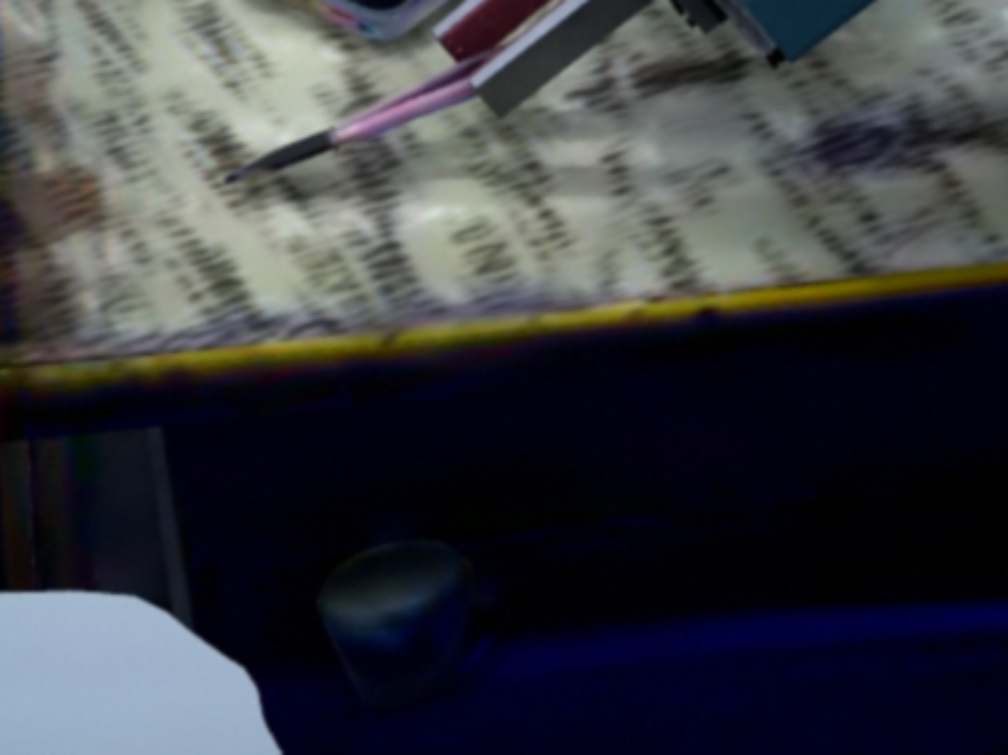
**More than 30 mm wide: is that true of the dark tapered cylinder? (yes/no)**
yes

**what is distance of the dark tapered cylinder to the camera
Reply in plain English.**
Roughly 1156 mm.

